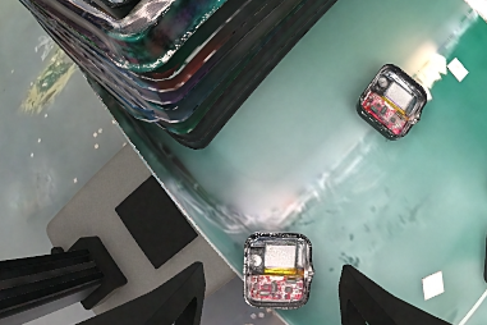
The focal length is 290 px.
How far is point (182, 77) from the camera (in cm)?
9.9
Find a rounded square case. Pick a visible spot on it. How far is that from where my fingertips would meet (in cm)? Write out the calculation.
Where the fingertips would meet: pixel (272, 276), depth ≈ 11.1 cm
Rounded square case: pixel (267, 265), depth ≈ 15.7 cm
Forward = object depth - fingertip depth = 15.7 - 11.1 = 4.6 cm
Right of the fingertips ≈ -0.1 cm
Down from the fingertips ≈ 1.1 cm
Total distance = √(forward² + right² + down²) = √(4.6² + (-0.1)² + 1.1²) = 4.7 cm
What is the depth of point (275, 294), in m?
0.153
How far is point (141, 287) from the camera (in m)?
0.668
